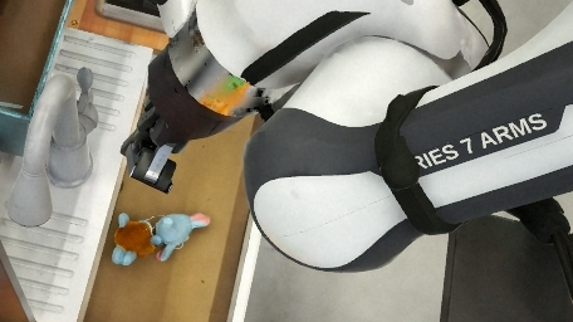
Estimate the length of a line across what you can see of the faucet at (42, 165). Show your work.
True size: about 13.1 cm
Endpoints: (22, 226), (71, 79)
Size in the image = sqrt((71 - 22)^2 + (226 - 79)^2) = 155 px
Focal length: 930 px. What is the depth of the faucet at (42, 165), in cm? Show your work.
Depth = focal length * true size / size in the image = 930 * 13.1 / 155 = 78.6 cm
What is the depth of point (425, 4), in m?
0.500
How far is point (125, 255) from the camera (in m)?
1.005
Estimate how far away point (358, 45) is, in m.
0.521
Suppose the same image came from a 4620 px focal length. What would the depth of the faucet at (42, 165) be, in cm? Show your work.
Depth = focal length * true size / size in the image = 4620 * 13.1 / 155 = 390.5 cm
